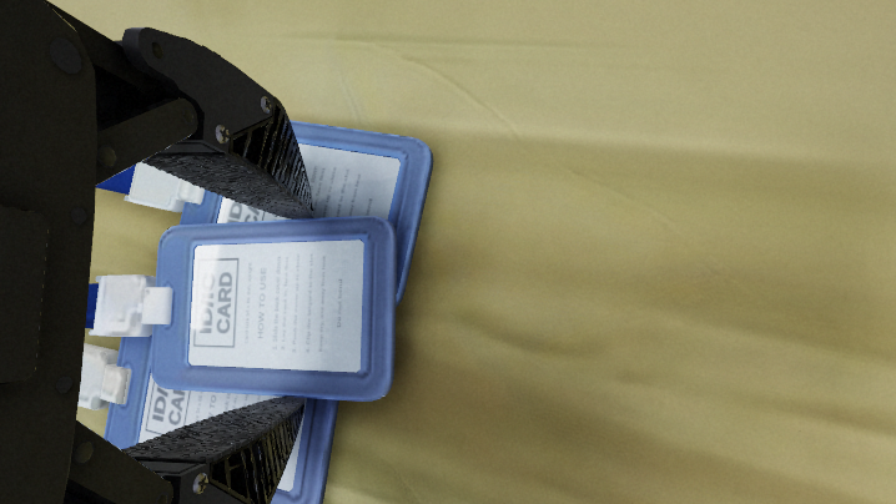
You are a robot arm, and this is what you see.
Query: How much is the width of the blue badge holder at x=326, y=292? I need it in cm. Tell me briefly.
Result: The true width of the blue badge holder at x=326, y=292 is 6.8cm.
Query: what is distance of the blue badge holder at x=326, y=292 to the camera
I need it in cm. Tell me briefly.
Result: Measured from the camera, the blue badge holder at x=326, y=292 is 18.4cm away.
